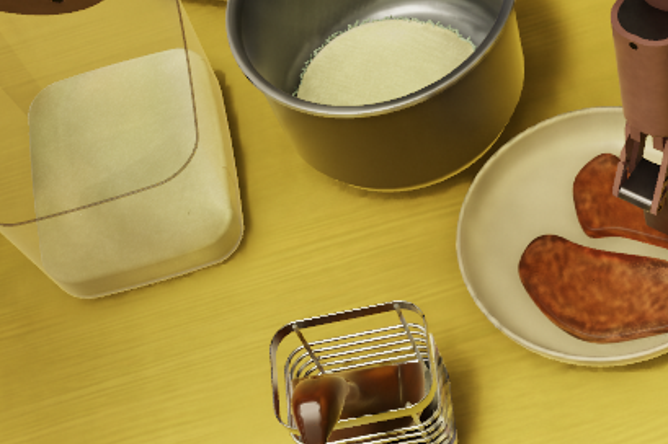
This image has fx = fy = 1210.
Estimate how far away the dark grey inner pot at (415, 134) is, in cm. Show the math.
Physical span ≈ 19.8 cm
Edges: (230, 48), (517, 27)
Span in the image = √((517 - 230)² + (48 - 27)²) = 288 px
Depth = focal length × physical span / span in the image = 1210 × 19.8 / 288 = 83.2 cm
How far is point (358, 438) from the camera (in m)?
0.74
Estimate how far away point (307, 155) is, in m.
0.89
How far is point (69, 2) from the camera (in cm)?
39.1
